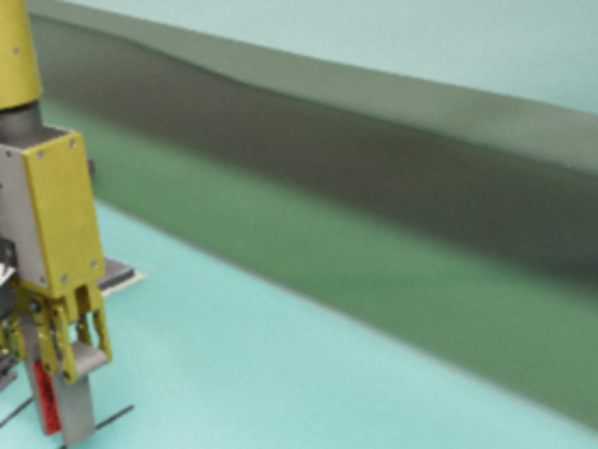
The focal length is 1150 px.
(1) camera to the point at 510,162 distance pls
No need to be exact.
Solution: 1.2 metres
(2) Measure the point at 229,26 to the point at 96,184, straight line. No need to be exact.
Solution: 0.7 metres
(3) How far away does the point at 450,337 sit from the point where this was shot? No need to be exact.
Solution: 0.9 metres
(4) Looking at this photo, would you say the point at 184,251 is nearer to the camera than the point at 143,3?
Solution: yep
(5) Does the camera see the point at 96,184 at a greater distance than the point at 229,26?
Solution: nope
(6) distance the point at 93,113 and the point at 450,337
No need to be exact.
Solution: 0.8 metres
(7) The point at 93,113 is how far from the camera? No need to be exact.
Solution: 1.5 metres
